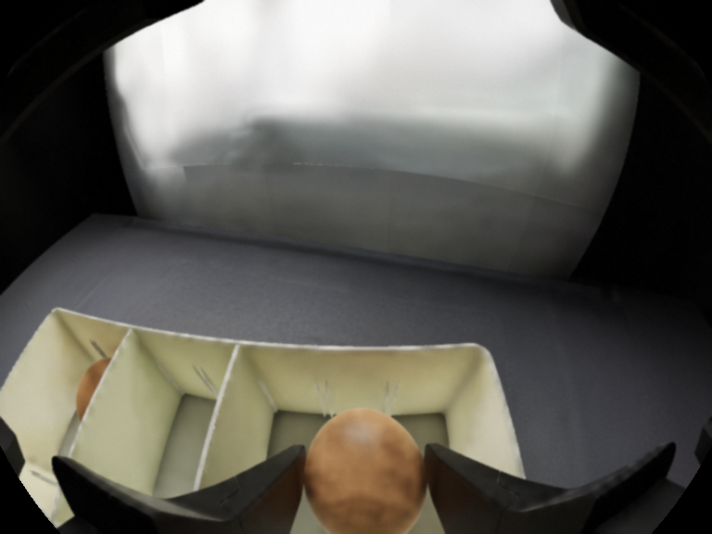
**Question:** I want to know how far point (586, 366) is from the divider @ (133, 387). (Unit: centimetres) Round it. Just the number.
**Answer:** 31

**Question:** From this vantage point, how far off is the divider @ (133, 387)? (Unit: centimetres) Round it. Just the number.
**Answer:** 10

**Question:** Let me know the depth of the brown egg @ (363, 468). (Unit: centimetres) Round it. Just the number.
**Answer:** 6

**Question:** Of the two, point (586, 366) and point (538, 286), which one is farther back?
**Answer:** point (538, 286)

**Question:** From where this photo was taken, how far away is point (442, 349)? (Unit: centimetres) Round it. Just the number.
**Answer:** 11

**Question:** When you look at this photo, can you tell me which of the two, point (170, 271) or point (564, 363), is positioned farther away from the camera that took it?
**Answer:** point (170, 271)

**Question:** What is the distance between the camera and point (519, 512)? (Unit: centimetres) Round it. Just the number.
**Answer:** 3

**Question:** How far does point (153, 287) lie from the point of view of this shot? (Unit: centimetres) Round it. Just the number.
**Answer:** 24

